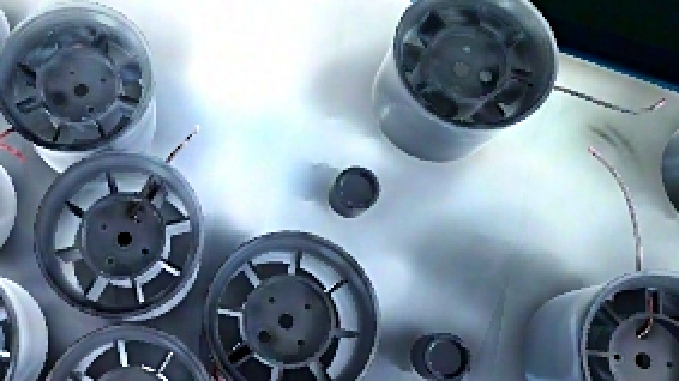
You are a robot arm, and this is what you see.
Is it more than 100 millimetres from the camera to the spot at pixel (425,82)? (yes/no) Yes.
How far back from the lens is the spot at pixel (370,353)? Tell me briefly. The z-distance from the camera to the spot at pixel (370,353) is 238 millimetres.
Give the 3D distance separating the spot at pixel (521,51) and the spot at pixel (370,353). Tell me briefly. Going straight from the spot at pixel (521,51) to the spot at pixel (370,353) covers 127 millimetres.
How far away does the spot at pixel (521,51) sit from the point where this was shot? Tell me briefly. Along the camera's viewing axis, the spot at pixel (521,51) is 286 millimetres out.
